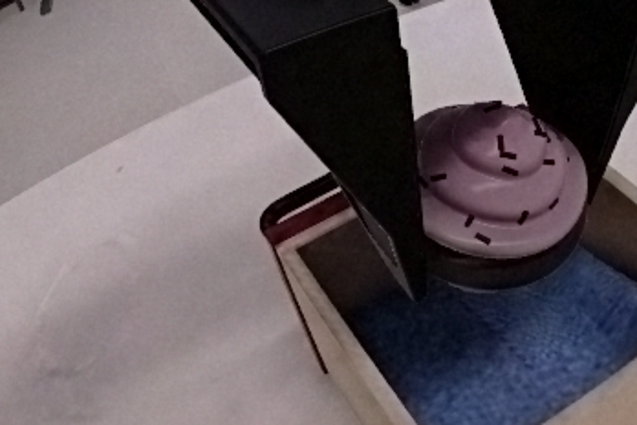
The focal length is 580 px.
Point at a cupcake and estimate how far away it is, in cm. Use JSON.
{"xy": [500, 239], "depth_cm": 12.3}
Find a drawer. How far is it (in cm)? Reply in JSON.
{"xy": [332, 255], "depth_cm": 19.7}
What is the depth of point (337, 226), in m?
0.190
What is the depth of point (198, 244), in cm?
31.9
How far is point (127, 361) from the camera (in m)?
0.273
